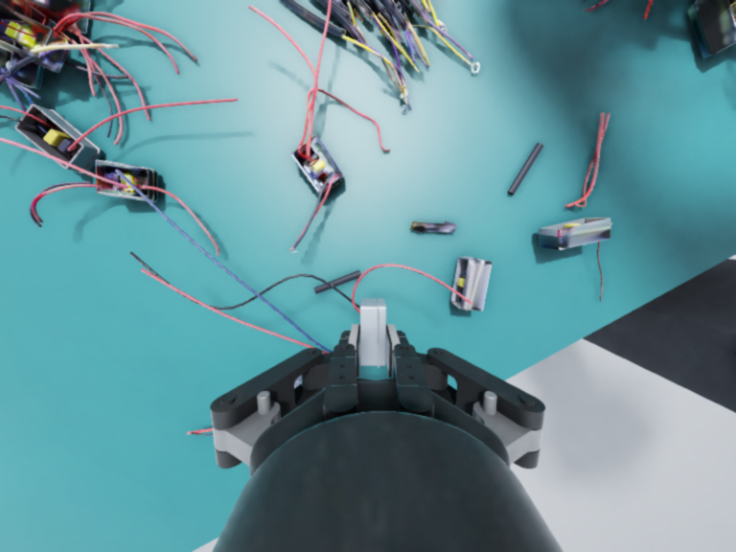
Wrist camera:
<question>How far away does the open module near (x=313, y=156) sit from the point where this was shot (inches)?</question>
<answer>About 8.3 inches.</answer>
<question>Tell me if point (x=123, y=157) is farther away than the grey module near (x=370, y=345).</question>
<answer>Yep.</answer>
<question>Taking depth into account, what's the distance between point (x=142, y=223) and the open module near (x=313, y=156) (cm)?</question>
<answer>About 17.4 centimeters.</answer>
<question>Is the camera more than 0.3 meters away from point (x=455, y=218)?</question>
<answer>Nope.</answer>
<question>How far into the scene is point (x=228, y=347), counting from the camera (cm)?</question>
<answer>About 25.6 centimeters.</answer>
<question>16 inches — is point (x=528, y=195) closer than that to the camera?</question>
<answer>Yep.</answer>
